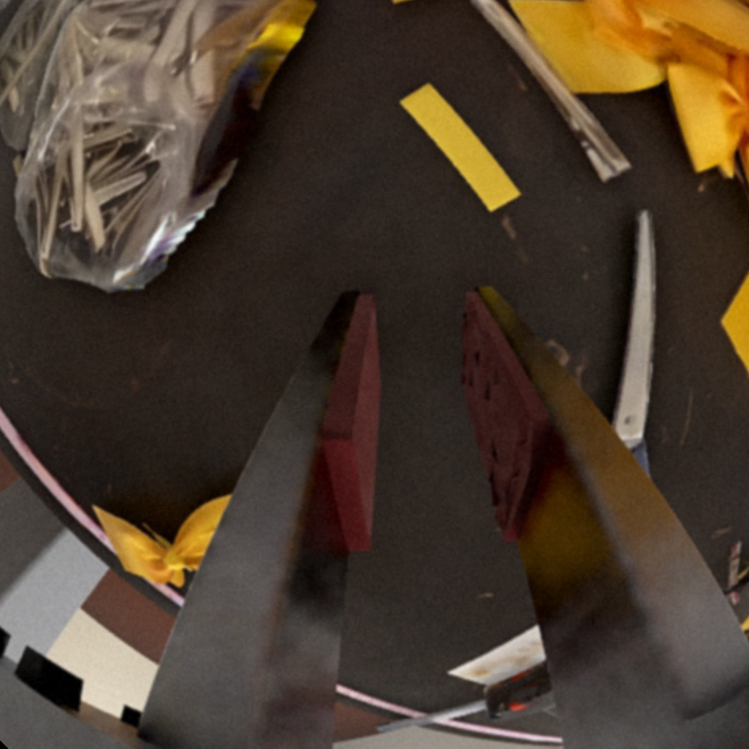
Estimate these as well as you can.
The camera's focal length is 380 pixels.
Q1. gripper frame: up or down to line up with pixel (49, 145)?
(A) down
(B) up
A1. B

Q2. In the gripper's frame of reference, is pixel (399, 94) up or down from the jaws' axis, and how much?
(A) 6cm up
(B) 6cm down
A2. A

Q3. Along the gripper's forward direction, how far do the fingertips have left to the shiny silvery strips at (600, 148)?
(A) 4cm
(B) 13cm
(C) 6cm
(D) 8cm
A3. A

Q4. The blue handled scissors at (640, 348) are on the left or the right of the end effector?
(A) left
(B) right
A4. B

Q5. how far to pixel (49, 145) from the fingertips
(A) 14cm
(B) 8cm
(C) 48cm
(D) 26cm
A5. A

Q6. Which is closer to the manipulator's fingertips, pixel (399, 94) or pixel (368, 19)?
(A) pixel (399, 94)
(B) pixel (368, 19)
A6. A

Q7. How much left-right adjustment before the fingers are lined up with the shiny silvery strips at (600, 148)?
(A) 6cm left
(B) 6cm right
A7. B

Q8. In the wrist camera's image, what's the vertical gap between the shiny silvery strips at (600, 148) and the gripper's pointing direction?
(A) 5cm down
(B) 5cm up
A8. B

